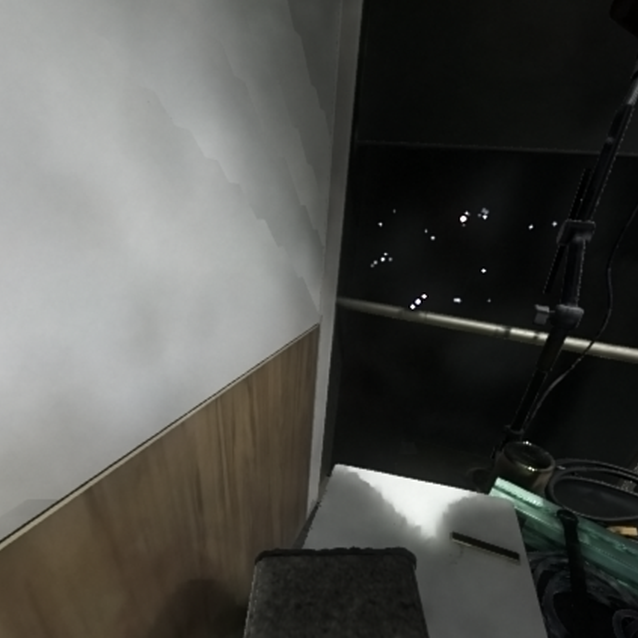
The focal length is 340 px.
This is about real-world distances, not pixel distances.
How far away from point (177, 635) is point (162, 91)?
2.935ft

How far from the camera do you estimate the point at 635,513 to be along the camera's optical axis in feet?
1.235

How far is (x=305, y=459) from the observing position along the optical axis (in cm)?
111.6

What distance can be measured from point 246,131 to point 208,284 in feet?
0.769

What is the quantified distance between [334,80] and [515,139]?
436 mm

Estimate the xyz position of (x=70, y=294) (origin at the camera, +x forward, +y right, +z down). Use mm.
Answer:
(355, -246, -7)

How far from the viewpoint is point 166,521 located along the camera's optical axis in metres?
0.496

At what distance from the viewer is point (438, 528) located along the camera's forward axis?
0.927ft

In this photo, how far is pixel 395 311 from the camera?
3.618 ft

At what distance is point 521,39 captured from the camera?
34.88 inches

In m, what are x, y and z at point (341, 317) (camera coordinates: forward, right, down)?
(1.314, 0.085, 0.053)

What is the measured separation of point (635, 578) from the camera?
0.836 ft

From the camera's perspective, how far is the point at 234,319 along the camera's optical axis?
618 mm

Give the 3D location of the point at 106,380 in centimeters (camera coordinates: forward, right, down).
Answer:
(39.1, -24.9, 8.9)

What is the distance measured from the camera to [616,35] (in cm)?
82.4

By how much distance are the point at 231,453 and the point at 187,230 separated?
0.430 m

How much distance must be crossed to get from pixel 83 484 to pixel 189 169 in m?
0.410
